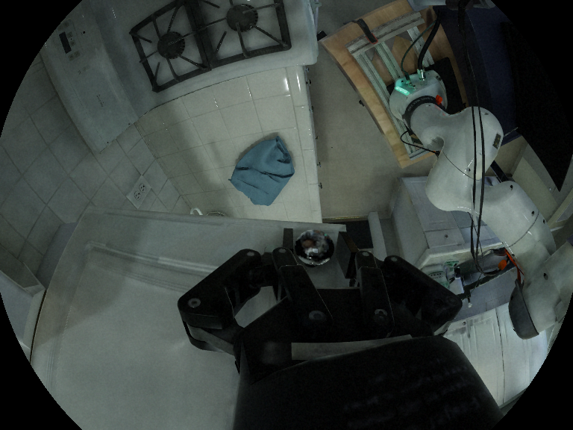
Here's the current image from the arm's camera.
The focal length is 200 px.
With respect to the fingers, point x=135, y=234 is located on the left.
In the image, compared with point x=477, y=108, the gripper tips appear lower.
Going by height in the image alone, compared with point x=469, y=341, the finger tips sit higher.
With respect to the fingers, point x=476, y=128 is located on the right.
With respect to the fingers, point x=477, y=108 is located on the right.
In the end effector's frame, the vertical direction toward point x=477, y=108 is up.
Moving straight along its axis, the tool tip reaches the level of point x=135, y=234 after 1.3 centimeters.
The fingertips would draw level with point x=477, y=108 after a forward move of 12.2 centimeters.
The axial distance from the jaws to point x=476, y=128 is 11.3 centimeters.
